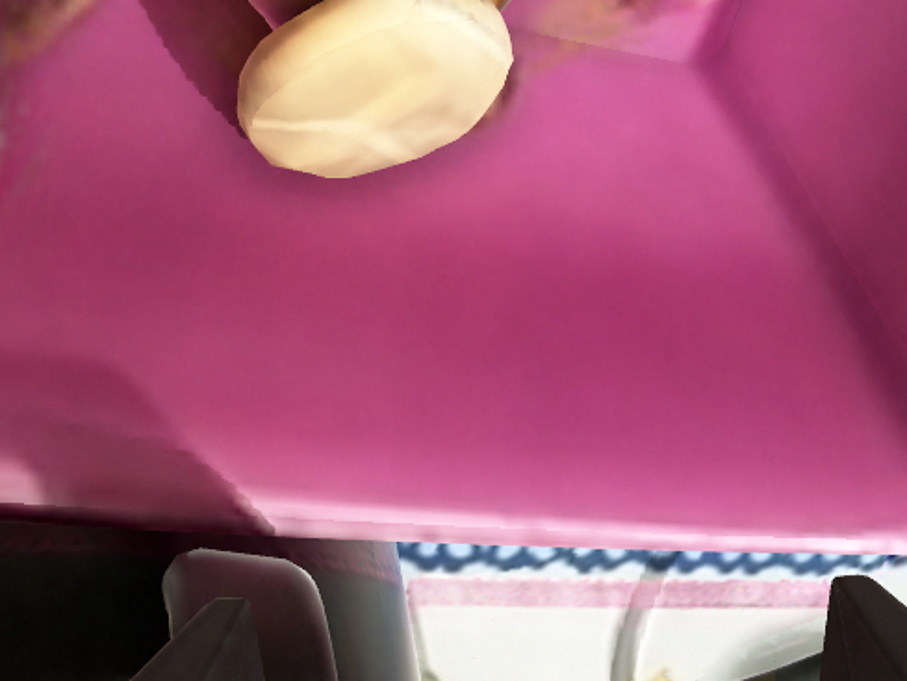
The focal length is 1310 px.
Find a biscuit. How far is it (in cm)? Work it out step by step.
Position in the image: (353, 51)
Edges: (250, 139), (500, 14)
Span in the image = sqrt((500 - 250)^2 + (139 - 14)^2) = 280 px
Real span ≈ 4.2 cm
Depth = focal length * real span / span in the image = 1310 * 4.2 / 280 = 19.6 cm
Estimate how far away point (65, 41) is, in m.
0.206
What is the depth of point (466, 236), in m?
0.220
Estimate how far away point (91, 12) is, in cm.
20.9
